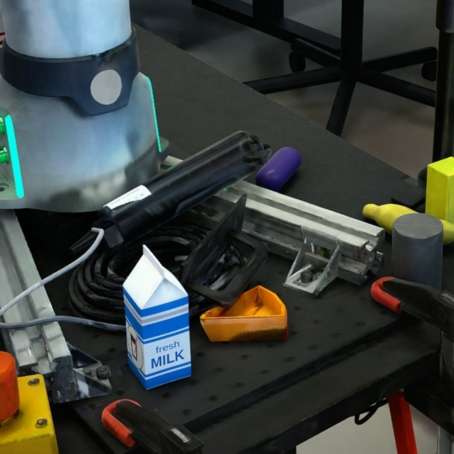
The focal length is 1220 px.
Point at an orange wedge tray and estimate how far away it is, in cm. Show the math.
Position in the image: (245, 323)
Edges: (202, 314), (286, 311)
Span in the image = sqrt((286 - 202)^2 + (314 - 311)^2) = 84 px
Actual span: about 6.8 cm
Distance = focal length * actual span / span in the image = 1220 * 6.8 / 84 = 98.8 cm
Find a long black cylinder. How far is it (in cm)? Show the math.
Position in the image: (230, 159)
Edges: (165, 170), (188, 209)
Span in the image = sqrt((188 - 165)^2 + (209 - 170)^2) = 45 px
Actual span: about 4.1 cm
Distance = focal length * actual span / span in the image = 1220 * 4.1 / 45 = 111.2 cm
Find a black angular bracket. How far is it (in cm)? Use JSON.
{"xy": [216, 244], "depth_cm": 103.5}
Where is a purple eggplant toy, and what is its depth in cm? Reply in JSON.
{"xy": [286, 161], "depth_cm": 123.7}
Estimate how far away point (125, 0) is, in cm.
104.4
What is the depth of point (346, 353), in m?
0.99
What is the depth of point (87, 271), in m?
1.04
